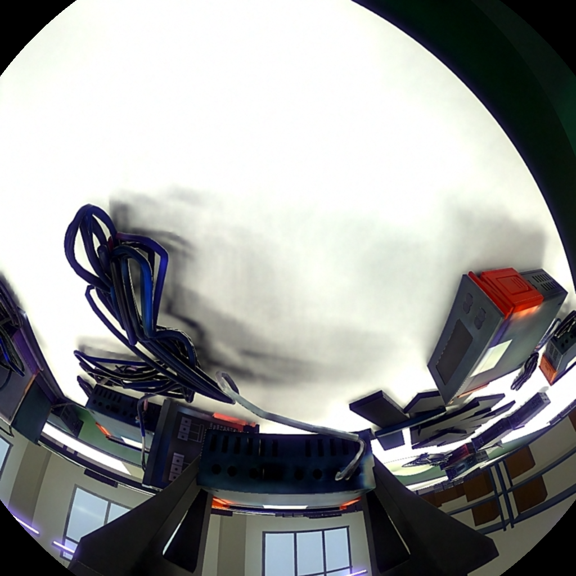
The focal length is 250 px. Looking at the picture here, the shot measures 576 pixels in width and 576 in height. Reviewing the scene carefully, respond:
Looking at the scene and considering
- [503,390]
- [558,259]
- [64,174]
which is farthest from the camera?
[503,390]

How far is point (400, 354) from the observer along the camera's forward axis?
13.8 cm

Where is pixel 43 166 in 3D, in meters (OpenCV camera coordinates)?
(-0.116, -0.057, 0.065)

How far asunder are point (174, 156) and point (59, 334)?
0.561 feet

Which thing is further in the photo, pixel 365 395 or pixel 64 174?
pixel 365 395

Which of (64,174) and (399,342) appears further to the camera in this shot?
(399,342)

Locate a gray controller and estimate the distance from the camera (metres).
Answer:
(223,473), 0.075 metres

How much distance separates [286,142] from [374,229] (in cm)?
4.7

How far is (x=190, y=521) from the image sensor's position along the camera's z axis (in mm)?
66

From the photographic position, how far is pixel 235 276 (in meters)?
0.104

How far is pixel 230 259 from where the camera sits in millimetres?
99

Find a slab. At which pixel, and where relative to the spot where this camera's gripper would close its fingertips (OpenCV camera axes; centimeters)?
[455, 415], offset (17.9, 5.5, 9.8)

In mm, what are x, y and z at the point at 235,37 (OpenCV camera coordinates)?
(-17, -81, 49)

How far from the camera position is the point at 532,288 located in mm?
82

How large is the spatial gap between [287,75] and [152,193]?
0.213 ft

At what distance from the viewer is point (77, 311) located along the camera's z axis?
4.58 inches

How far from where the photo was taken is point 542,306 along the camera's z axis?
0.263ft

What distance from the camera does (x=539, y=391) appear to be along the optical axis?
25.1 cm

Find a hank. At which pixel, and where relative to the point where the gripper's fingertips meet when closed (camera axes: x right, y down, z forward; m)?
(13, 323), offset (-0.223, -0.052, 0.012)
